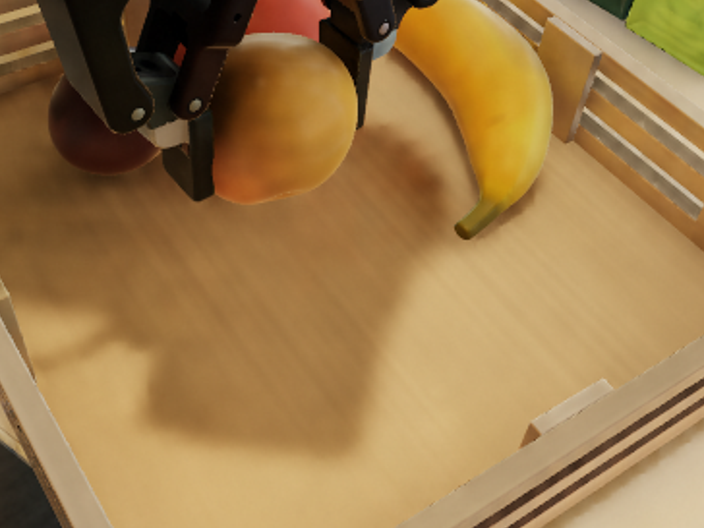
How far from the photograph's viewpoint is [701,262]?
383mm

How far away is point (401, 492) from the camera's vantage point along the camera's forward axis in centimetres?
30.4

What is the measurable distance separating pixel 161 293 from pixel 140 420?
0.06 meters

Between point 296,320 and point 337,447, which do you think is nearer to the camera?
point 337,447

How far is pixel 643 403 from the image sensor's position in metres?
0.28

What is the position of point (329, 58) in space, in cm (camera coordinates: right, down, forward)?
(-0.7, -6.7, 30.1)

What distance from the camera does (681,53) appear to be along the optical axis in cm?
48.2

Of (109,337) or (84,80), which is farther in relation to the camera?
(109,337)

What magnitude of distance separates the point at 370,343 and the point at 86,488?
13.0 centimetres

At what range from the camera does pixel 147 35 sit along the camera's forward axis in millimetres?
268

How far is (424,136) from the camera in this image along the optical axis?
1.383ft

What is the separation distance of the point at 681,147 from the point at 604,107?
0.126ft

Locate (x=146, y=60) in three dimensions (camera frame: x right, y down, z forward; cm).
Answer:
(-5.9, -5.9, 26.5)

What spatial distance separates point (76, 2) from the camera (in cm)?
21.8

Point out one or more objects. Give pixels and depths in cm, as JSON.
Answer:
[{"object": "yellow peach", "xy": [291, 113], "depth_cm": 28.4}, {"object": "yellow banana", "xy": [511, 113], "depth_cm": 38.4}]

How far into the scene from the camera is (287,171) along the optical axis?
292 millimetres

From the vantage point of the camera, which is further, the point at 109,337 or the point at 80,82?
the point at 109,337

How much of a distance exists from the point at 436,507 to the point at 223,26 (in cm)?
14.1
